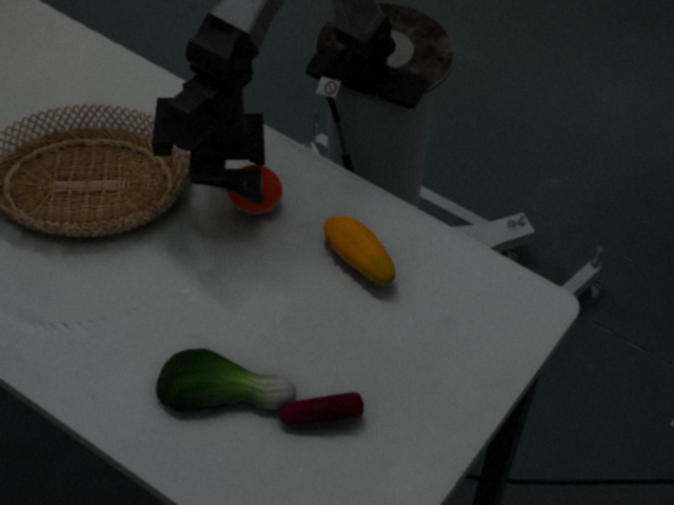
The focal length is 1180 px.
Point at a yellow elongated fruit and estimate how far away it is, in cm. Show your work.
Pixel: (361, 243)
Endpoints: (347, 263), (374, 235)
Apparent span = sqrt((374 - 347)^2 + (263 - 235)^2) = 39 px
True span: about 5.6 cm
Distance from the camera = focal length * true span / apparent span = 1180 * 5.6 / 39 = 169.4 cm
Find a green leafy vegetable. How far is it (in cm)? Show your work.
Pixel: (210, 387)
Endpoints: (157, 379), (288, 379)
Apparent span = 288 - 157 = 131 px
True span: about 17.2 cm
Distance from the camera = focal length * true span / apparent span = 1180 * 17.2 / 131 = 154.9 cm
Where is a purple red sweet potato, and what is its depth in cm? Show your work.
Pixel: (304, 411)
Endpoints: (279, 415), (363, 403)
Apparent span = sqrt((363 - 279)^2 + (415 - 403)^2) = 85 px
True span: about 11.1 cm
Distance from the camera = focal length * true span / apparent span = 1180 * 11.1 / 85 = 154.1 cm
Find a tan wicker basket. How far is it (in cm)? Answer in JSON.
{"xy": [93, 166], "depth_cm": 181.8}
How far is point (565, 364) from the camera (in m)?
2.533
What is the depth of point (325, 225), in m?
1.719
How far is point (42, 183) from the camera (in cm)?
179.1
